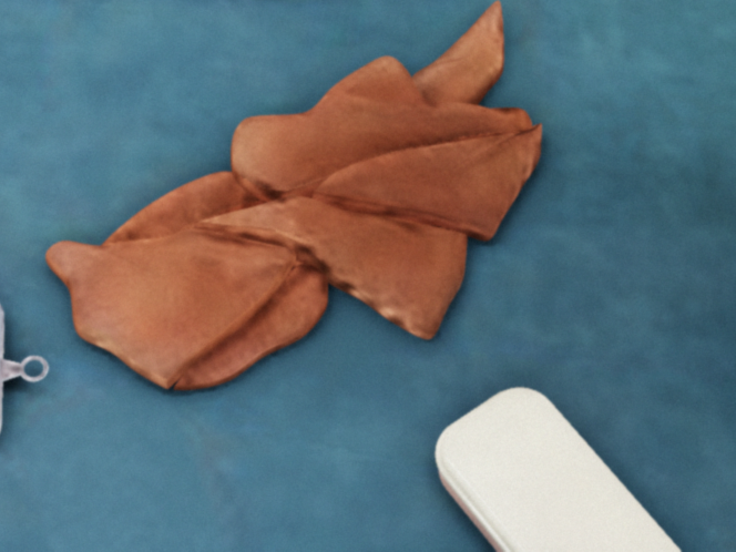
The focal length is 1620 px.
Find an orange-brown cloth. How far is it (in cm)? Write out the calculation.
Location: (398, 197)
Edge pixels: (93, 343), (541, 133)
Size in pixels = √((541 − 93)² + (343 − 133)²) = 495 px
Actual size ≈ 20.8 cm
Distance from the camera = focal length × actual size / size in pixels = 1620 × 20.8 / 495 = 68.1 cm
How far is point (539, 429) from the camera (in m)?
0.595
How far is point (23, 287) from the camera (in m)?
0.644
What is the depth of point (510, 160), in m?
0.671
